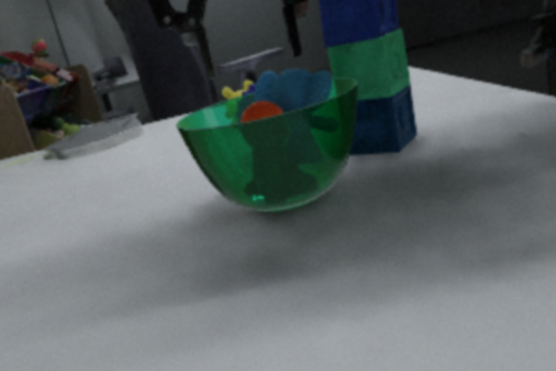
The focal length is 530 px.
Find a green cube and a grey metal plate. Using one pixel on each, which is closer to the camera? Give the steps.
Green cube: pixel (388, 70), depth ≈ 48.0 cm
Grey metal plate: pixel (77, 147), depth ≈ 91.1 cm
Compare the depths: 48.0 < 91.1
Closer to the camera: green cube
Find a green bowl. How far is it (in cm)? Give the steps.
Location: (259, 151)
Edges: (198, 164), (353, 135)
Span in pixels = sqrt((353 - 198)^2 + (164 - 135)^2) = 158 px
Physical span ≈ 12.2 cm
Distance = focal length * physical span / span in pixels = 530 * 12.2 / 158 = 40.9 cm
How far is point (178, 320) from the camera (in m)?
0.306
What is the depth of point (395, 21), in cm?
50.4
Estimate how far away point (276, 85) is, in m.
0.470
